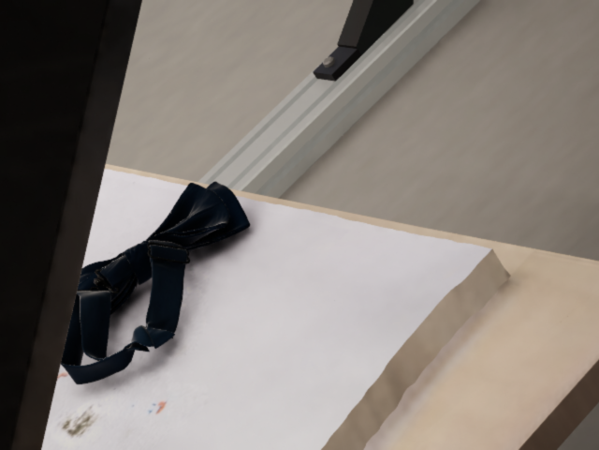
Is the dark navy bow tie located at (151, 260) nearer to the point the photo was taken from than the point at (28, 369)? (Y/N)
Answer:
N.
Quick one: the point at (79, 307) or the point at (511, 436), which is farther out from the camera?
Answer:
The point at (79, 307).
Tell me the distance between the camera and the point at (40, 212). (in feet)
Answer:
About 3.4 ft.
How far back from the lens is the point at (62, 362), in feet?
Answer:
About 5.0 ft.
Find the distance between the point at (53, 108) and the camera. (in feet)
Answer:
About 3.3 ft.
What distance separates the point at (535, 364) from the dark navy bow tie located at (151, 260), in feet?
Answer:
About 0.9 ft.
